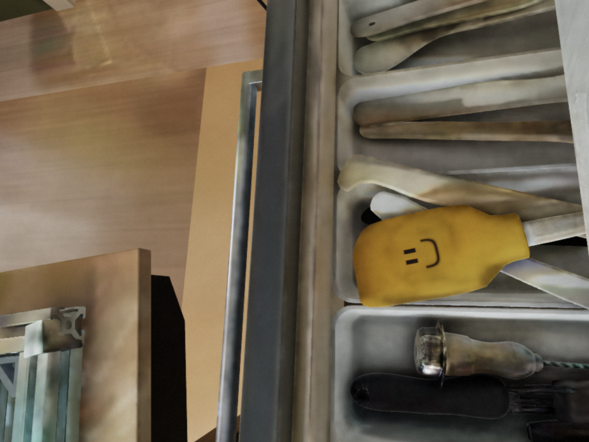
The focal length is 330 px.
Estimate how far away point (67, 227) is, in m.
1.365
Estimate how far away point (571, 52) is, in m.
0.158
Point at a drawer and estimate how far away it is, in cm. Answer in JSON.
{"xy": [280, 260], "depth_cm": 19.5}
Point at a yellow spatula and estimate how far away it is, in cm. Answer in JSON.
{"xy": [443, 255], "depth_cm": 22.8}
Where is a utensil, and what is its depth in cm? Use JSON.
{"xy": [438, 347], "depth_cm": 23.3}
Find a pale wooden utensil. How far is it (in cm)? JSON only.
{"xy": [353, 171], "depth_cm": 26.0}
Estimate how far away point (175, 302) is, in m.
0.413
